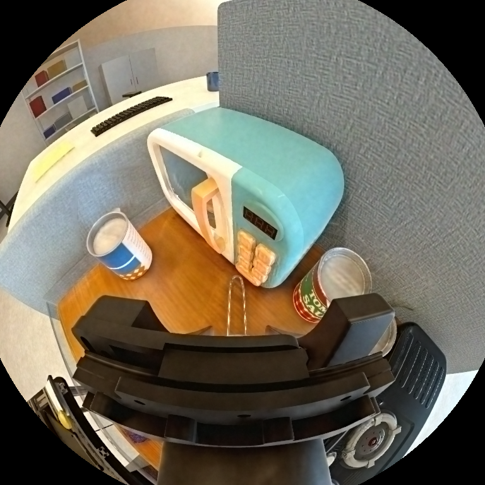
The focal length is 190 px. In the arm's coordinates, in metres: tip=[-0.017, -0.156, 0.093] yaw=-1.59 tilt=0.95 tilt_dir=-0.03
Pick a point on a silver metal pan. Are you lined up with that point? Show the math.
Silver metal pan: pixel (228, 304)
Going straight down, the gripper lands at: (239, 333)
Gap right in the image ≈ -0.011 m
Gap up in the image ≈ 0.031 m
Image right, in the arm's axes = (cos(yaw), sin(yaw)) = (cos(-1.59), sin(-1.59)) = (-0.019, -1.000)
Image up, in the arm's axes = (-sin(yaw), cos(yaw)) = (1.000, -0.019)
Move = gap right × image right + gap up × image up = -0.011 × (-0.019, -1.000) + 0.031 × (1.000, -0.019) = (0.031, 0.010) m
New position = tip + move = (-0.017, -0.156) + (0.031, 0.010) = (0.014, -0.146) m
Length of the move = √(0.031² + 0.010²) = 0.033 m
Lined up (within 0.02 m)? 0.033 ≥ 0.02, so no
